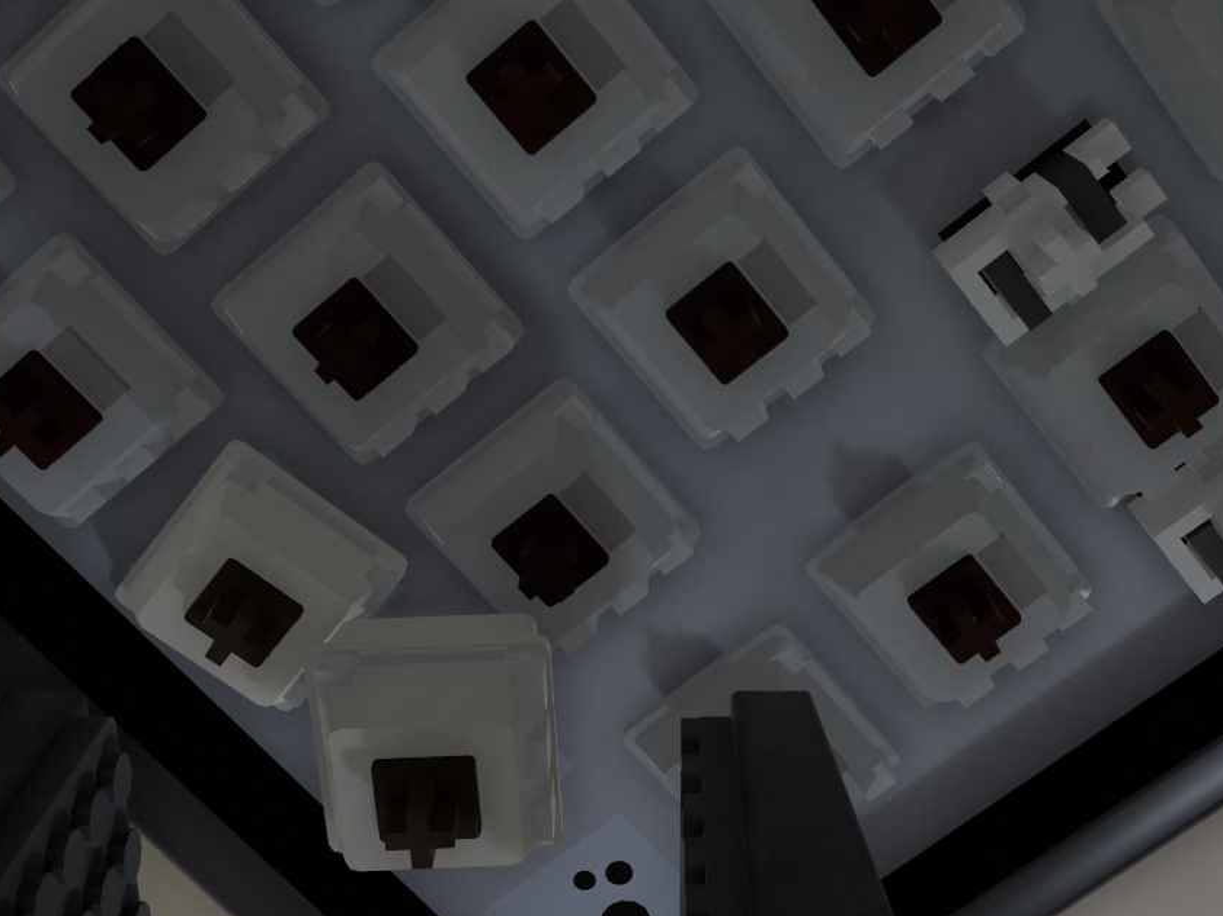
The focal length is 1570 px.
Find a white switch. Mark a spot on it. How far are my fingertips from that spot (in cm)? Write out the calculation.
Where the fingertips would meet: pixel (411, 883), depth ~ 9.5 cm
White switch: pixel (397, 718), depth ~ 9.3 cm
Forward = object depth - fingertip depth = 9.3 - 9.5 = -0.2 cm
Right of the fingertips ~ -0.1 cm
Down from the fingertips ~ -1.0 cm
Total distance = sqrt(forward**2 + right**2 + down**2) = sqrt((-0.2)**2 + (-0.1)**2 + (-1.0)**2) = 1.0 cm
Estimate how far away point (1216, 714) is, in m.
0.11
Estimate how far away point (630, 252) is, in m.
0.10
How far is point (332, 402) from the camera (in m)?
0.10
